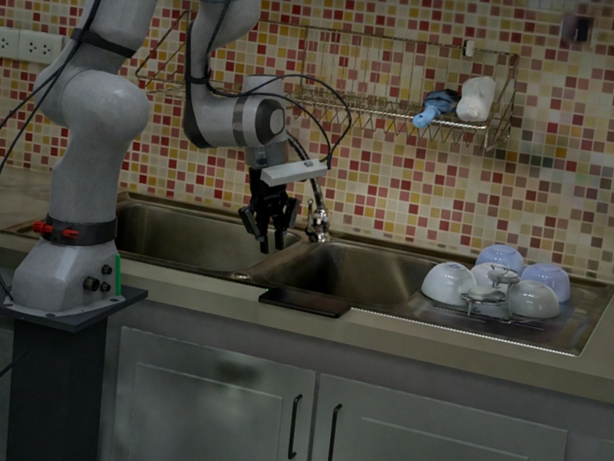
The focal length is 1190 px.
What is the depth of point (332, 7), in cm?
263.6
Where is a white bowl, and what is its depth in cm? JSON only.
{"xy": [451, 285], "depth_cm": 225.0}
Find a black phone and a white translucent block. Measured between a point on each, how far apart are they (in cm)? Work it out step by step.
Black phone: pixel (274, 293), depth ≈ 213.7 cm
White translucent block: pixel (475, 107), depth ≈ 235.7 cm
Gap in the image plane ≈ 51.5 cm
Depth gap = 235.7 − 213.7 = 22.0 cm
Distance = √(gap in the image plane² + depth gap²) = √(51.5² + 22.0²) = 56.0 cm
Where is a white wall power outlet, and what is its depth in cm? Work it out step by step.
Location: (37, 48)
Opposite edges: (38, 62), (42, 32)
Apparent size = √((42 − 38)² + (62 − 32)²) = 30 px
Real size ≈ 7.4 cm
Depth = focal length × real size ÷ apparent size = 1190 × 7.4 ÷ 30 = 293.5 cm
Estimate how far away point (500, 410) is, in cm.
200.4
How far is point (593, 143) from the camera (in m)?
2.474
